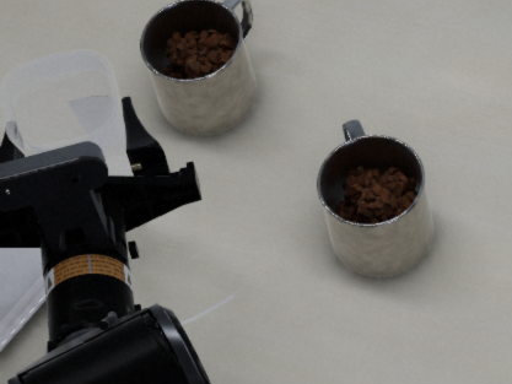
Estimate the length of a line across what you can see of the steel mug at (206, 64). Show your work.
Actual size ≈ 8.0 cm
Endpoints: (149, 74), (249, 58)
Size in pixels = √((249 − 149)² + (74 − 58)²) = 101 px
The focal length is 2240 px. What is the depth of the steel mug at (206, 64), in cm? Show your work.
Depth = focal length × actual size / size in pixels = 2240 × 8.0 / 101 = 177.4 cm
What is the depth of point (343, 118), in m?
1.792
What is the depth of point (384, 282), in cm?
171.1
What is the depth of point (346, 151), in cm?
169.2
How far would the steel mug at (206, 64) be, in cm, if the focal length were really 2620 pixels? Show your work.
Depth = focal length × actual size / size in pixels = 2620 × 8.0 / 101 = 207.5 cm
